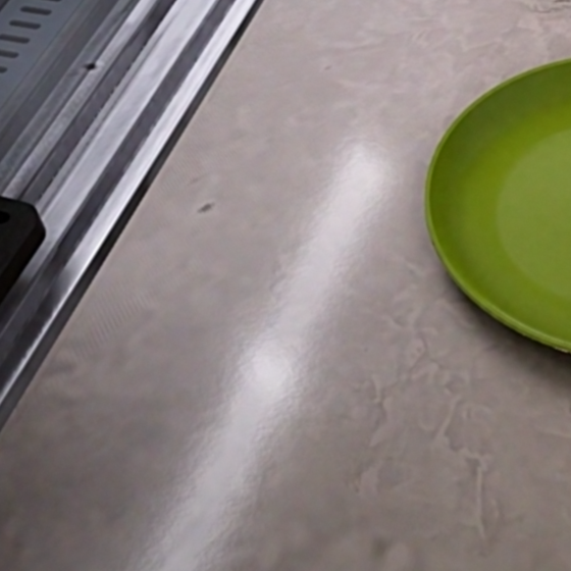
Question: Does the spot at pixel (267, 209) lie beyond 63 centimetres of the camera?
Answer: no

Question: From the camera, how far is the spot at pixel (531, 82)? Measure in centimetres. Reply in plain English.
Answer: 46.1 centimetres from the camera.

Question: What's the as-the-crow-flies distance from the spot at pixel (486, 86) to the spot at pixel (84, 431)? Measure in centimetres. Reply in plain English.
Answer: Approximately 22.7 centimetres.

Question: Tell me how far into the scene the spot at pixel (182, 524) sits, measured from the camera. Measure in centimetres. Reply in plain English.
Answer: 37.8 centimetres, roughly.

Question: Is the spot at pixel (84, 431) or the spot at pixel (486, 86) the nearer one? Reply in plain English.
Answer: The spot at pixel (84, 431), I think.

